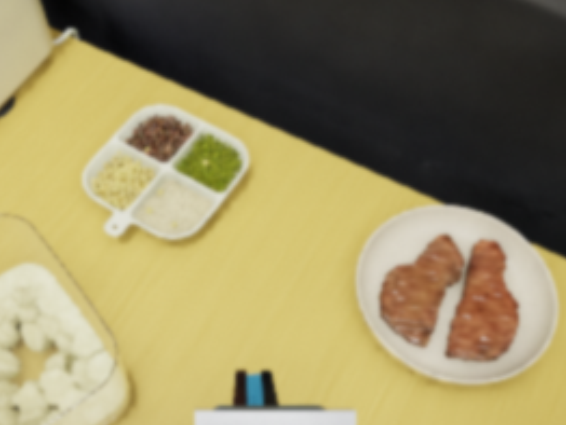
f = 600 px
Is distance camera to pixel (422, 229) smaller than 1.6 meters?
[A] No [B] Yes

[B]

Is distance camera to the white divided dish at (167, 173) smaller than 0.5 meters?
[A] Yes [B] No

[B]

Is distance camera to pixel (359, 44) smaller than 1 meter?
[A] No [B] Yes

[B]

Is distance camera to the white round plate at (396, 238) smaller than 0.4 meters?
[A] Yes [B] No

[B]

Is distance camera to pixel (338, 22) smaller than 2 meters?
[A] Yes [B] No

[A]

